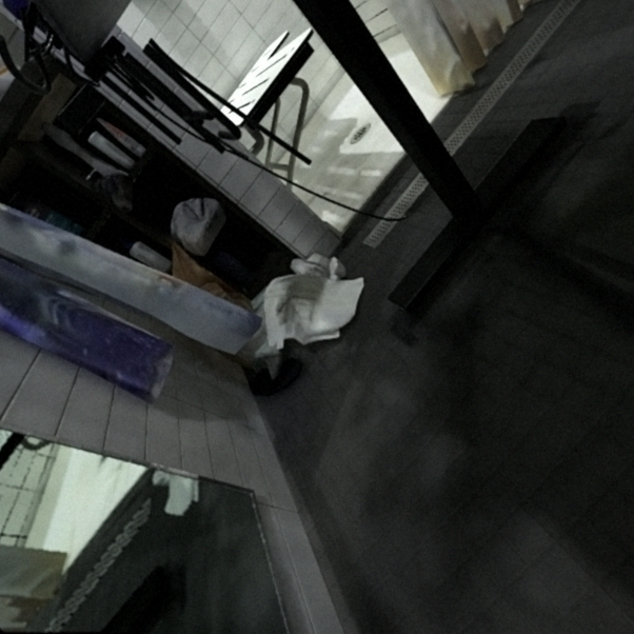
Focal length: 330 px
The grey cloth at (194, 226) and the white shower seat at (278, 79): distance?
484 mm.

Give the depth of the grey cloth at (194, 226) relative to the camera.
937 mm.

Is the white shower seat at (278, 79) nearer the camera than point (354, 476) is? Yes or no?
No.

